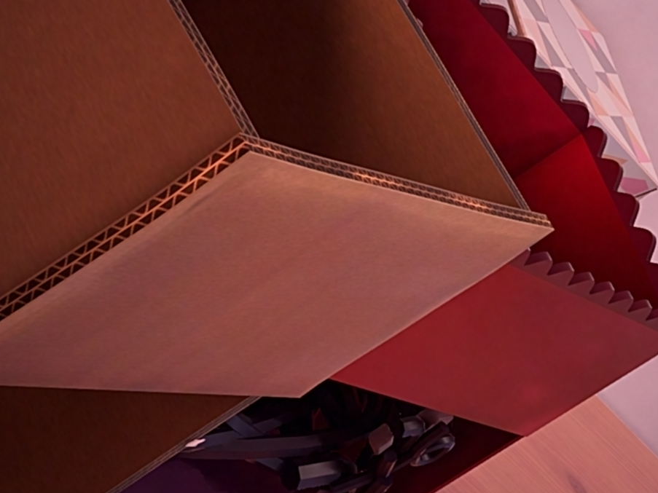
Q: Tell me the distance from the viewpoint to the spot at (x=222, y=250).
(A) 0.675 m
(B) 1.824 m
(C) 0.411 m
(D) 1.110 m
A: C
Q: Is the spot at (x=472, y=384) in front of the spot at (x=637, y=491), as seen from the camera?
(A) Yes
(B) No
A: A
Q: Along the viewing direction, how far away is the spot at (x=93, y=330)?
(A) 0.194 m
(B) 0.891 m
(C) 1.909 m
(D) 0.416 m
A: D
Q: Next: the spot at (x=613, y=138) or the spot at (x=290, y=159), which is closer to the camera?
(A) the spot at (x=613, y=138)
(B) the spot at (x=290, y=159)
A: B
